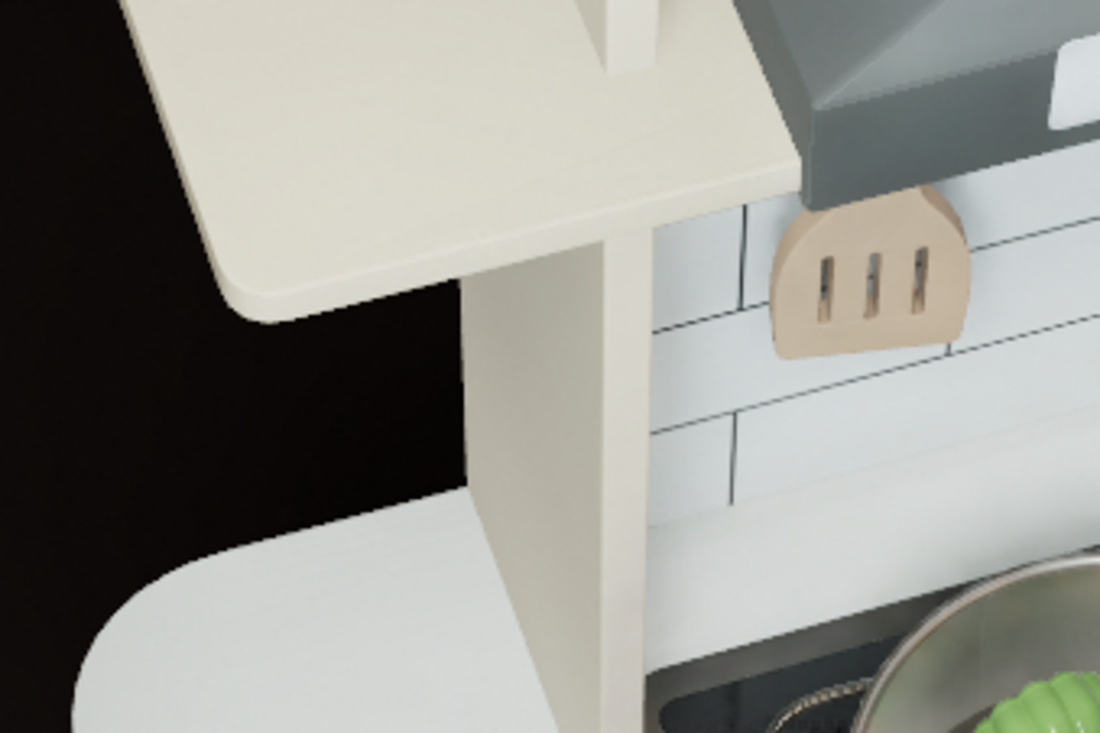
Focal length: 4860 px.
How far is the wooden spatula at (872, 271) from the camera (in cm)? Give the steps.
Real size ≈ 4.1 cm
Opposite edges: (769, 282), (970, 261)
Size in pixels = √((970 − 769)² + (282 − 261)²) = 202 px
Depth = focal length × real size ÷ size in pixels = 4860 × 4.1 ÷ 202 = 98.6 cm
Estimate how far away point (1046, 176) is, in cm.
102.1
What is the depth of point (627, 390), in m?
0.893
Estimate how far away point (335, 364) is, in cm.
175.7
